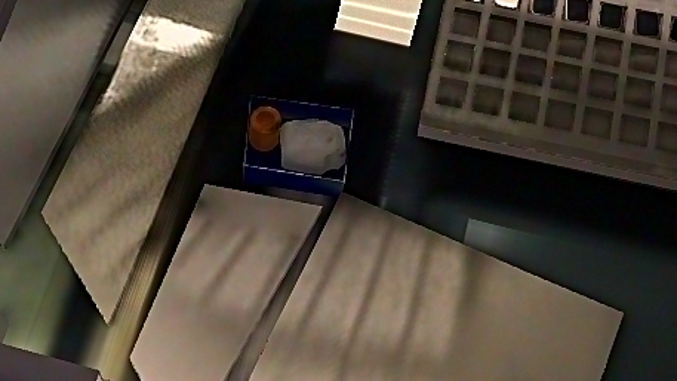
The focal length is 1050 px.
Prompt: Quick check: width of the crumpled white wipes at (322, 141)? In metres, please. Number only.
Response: 0.10

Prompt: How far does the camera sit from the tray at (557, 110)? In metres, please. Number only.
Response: 1.62

